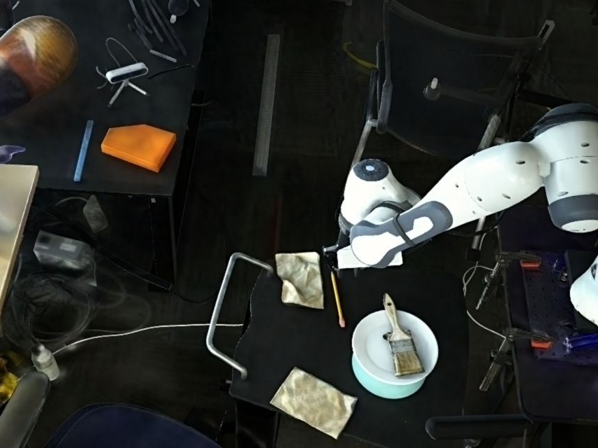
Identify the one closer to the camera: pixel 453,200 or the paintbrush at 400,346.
Pixel 453,200 is nearer.
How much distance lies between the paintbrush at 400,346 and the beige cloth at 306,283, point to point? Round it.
Estimated: 1 ft.
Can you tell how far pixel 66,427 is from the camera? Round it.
Pixel 66,427 sits about 7 ft away.
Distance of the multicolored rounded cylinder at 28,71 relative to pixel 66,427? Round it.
That's roughly 4 ft.
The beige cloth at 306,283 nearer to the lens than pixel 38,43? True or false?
true
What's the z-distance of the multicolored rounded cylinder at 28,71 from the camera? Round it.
8 ft or so.
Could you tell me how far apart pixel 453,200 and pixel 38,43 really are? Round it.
It's about 5 ft.
